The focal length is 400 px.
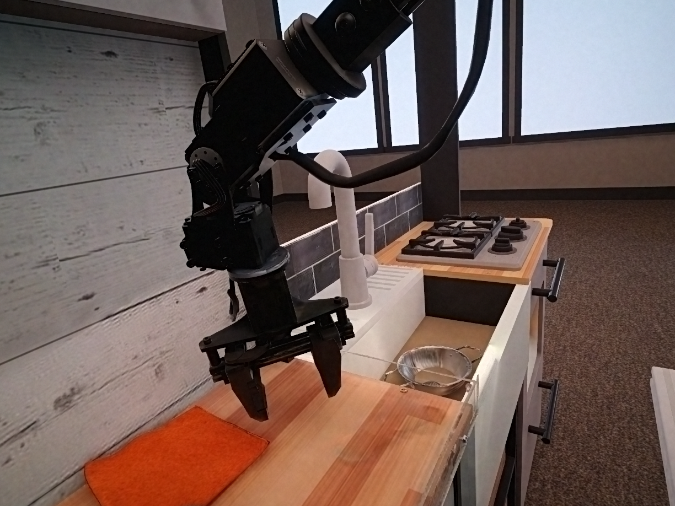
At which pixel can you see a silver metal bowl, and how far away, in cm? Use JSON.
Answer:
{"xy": [429, 355], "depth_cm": 59.0}

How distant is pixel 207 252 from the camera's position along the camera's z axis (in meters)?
0.23

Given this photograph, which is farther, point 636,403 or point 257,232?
point 636,403

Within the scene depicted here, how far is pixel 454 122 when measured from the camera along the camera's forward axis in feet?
0.49

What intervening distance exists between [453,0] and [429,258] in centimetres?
55.3

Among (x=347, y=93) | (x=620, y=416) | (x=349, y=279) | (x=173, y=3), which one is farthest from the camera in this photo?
(x=620, y=416)

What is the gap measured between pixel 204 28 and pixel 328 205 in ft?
0.69

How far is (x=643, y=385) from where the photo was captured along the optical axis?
1.13m

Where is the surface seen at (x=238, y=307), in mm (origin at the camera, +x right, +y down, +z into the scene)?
(-63, 34, 255)

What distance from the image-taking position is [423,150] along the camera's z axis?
0.517 ft

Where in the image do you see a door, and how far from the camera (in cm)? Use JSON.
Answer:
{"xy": [528, 401], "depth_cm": 78.0}

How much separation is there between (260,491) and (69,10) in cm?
35.5

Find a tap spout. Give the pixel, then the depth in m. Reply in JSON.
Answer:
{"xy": [348, 241], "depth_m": 0.551}

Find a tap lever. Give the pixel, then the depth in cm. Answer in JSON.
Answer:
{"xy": [370, 238], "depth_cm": 61.0}

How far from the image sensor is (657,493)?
0.82 meters

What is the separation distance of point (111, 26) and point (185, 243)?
0.20 m

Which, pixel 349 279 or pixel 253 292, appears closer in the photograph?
pixel 253 292

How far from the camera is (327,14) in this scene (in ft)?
0.54

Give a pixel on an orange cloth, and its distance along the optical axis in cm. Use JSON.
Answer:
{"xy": [123, 482], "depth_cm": 30.6}

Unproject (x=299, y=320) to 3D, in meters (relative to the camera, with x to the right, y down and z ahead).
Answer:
(-0.025, 0.044, 0.261)

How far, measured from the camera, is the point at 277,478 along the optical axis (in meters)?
0.30

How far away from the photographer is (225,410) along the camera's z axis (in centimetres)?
38.7
